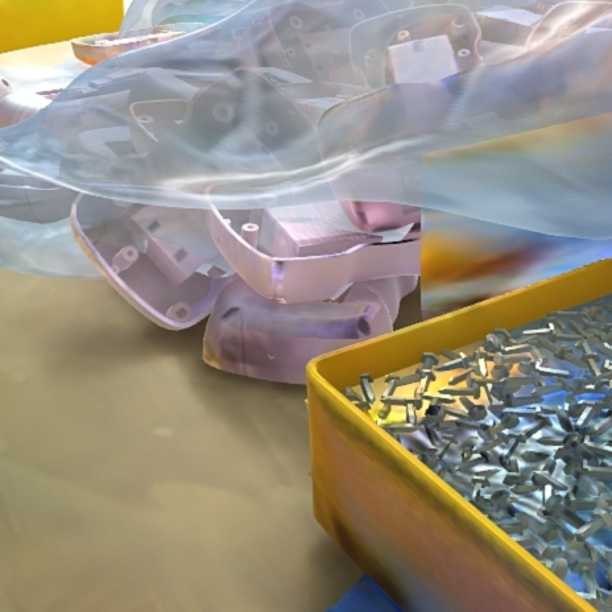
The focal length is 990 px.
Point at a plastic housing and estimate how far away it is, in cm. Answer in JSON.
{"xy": [183, 304], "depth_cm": 30.8}
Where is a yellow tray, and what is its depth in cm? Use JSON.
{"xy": [426, 569], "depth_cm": 18.0}
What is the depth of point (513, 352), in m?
0.23
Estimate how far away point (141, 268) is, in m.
0.32
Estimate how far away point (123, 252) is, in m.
0.30
